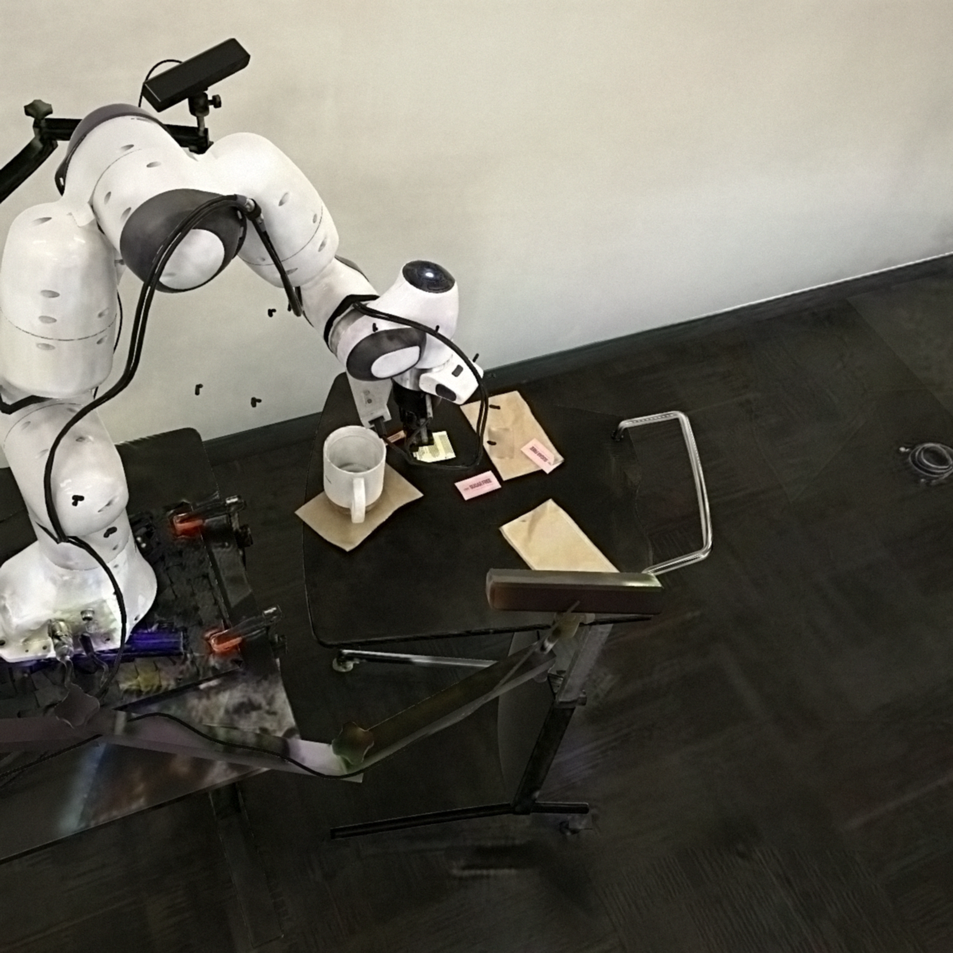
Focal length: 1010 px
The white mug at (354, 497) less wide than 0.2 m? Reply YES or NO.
YES

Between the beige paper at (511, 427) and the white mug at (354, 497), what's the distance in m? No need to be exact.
0.3

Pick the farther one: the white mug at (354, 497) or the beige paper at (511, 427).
beige paper

